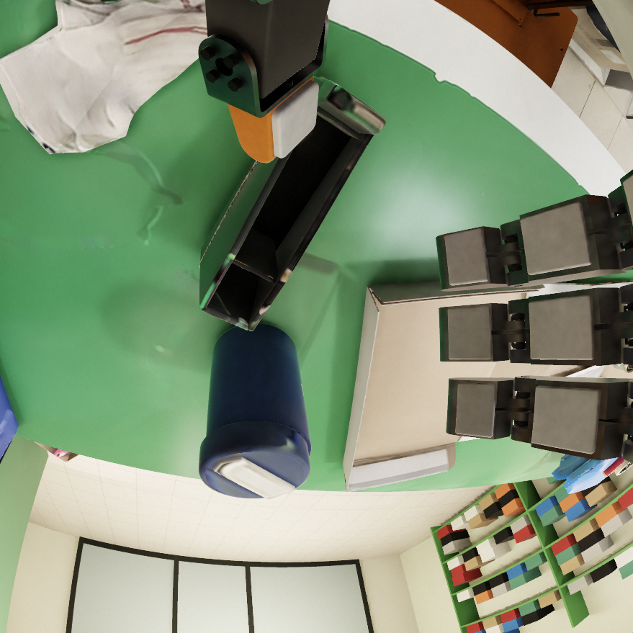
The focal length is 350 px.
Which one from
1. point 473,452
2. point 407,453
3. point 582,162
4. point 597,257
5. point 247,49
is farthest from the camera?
point 473,452

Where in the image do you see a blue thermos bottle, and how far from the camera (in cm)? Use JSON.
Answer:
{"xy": [273, 388], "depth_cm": 26.3}

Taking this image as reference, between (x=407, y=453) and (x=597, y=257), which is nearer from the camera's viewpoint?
(x=597, y=257)

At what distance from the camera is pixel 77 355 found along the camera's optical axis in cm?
31.7

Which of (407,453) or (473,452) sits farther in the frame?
(473,452)

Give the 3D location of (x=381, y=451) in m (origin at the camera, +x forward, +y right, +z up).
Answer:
(0.500, 0.099, -0.202)

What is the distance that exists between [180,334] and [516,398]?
288 mm

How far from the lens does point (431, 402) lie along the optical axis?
1.468 feet

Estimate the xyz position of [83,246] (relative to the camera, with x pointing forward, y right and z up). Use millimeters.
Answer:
(253, -200, 61)

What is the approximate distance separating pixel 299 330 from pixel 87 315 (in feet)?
0.70

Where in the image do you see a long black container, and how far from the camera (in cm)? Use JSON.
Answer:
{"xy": [295, 186], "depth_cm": 24.9}

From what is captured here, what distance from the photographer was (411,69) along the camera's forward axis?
0.703 ft

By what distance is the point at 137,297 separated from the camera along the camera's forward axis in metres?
0.29

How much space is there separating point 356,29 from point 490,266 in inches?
7.52

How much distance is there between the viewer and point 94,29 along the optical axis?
0.14 metres

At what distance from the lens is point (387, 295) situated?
298mm

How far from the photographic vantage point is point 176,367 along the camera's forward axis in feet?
1.14

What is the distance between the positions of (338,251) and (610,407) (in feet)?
0.78

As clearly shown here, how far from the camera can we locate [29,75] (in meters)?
0.15
